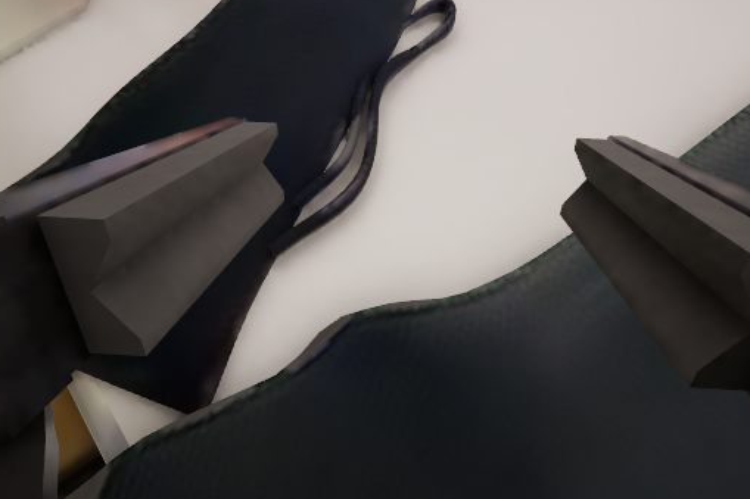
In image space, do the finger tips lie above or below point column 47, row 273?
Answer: above
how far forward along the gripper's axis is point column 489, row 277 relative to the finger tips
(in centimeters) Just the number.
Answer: 5.5
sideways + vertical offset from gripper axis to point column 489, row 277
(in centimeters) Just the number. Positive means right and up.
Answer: +3.0, -6.7
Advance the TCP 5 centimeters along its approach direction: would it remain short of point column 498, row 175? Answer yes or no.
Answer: yes
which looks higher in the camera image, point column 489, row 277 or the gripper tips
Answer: the gripper tips
